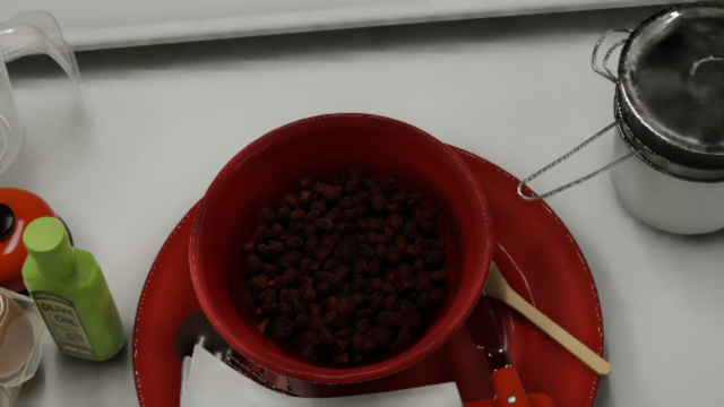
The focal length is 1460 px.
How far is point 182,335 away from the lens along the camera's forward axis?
31.54 inches

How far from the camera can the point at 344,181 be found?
0.847 meters

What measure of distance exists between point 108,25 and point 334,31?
0.479ft

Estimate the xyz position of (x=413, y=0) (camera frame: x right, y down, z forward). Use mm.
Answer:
(33, -131, 939)

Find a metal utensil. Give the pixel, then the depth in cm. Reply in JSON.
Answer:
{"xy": [634, 139], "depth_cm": 79.8}

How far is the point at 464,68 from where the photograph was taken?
3.003ft

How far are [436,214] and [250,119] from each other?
0.151 meters

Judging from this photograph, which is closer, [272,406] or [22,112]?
[272,406]

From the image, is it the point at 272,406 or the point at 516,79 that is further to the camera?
the point at 516,79

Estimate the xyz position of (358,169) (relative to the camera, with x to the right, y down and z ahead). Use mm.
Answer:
(-2, -20, 834)

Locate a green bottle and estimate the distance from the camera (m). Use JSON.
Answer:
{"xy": [72, 312], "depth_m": 0.767}

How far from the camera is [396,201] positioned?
0.821 meters

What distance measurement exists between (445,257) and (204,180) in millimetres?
166

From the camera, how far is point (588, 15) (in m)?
0.933

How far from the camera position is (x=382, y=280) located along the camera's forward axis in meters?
0.805

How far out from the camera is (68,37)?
90.4 cm

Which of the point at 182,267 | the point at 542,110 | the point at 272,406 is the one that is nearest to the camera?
the point at 272,406

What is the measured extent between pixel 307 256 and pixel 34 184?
0.186 metres

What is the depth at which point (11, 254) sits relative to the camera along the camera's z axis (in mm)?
817
